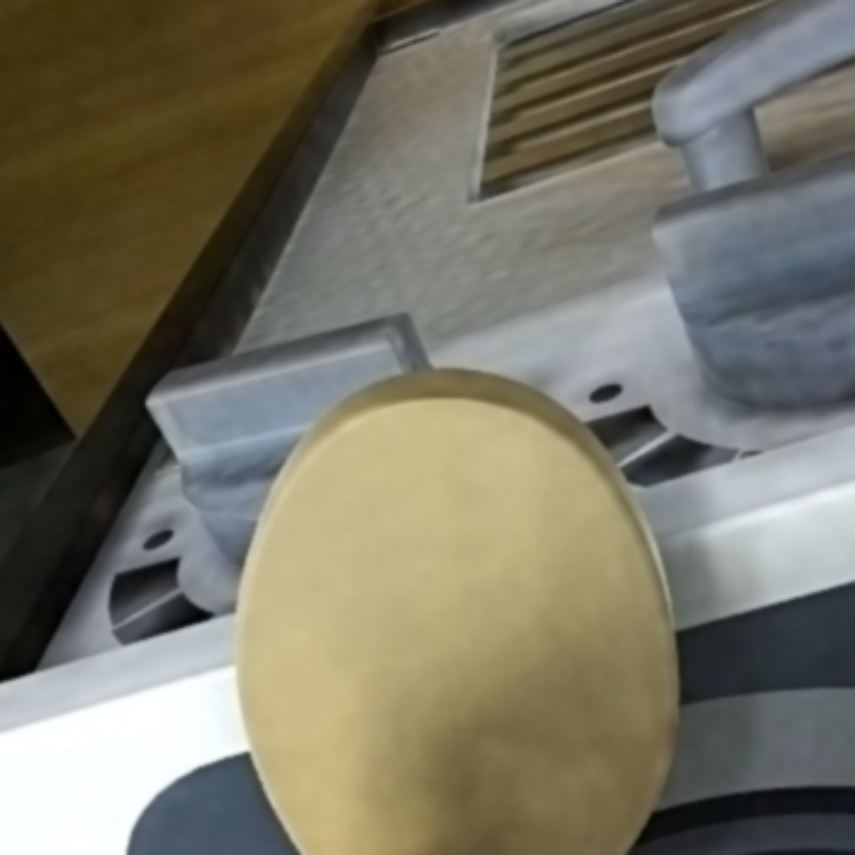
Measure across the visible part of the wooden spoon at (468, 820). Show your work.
True size ~ 3.5 cm
Edge pixels: (279, 820), (646, 820)
Apparent size = 646 - 279 = 367 px
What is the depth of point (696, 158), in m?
0.212
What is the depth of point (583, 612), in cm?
10.4
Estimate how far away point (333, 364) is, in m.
0.155
